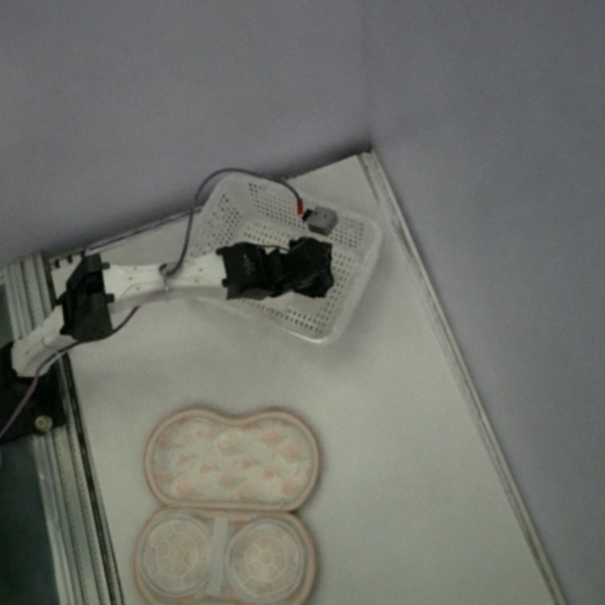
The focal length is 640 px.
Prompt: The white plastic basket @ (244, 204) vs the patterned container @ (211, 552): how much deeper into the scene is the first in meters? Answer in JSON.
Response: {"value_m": 0.216}

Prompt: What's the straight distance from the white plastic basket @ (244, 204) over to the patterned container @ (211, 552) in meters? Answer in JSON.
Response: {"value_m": 0.678}

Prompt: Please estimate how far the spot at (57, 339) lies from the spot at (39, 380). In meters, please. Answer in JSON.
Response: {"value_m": 0.178}

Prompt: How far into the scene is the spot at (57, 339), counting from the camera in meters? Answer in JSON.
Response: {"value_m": 1.026}

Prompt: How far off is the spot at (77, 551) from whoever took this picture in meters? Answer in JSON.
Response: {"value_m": 1.175}

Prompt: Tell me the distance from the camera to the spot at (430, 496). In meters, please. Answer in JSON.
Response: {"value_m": 1.116}

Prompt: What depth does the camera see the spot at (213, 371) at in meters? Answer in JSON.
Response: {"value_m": 1.248}

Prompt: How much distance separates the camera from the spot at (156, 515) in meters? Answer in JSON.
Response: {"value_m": 1.145}

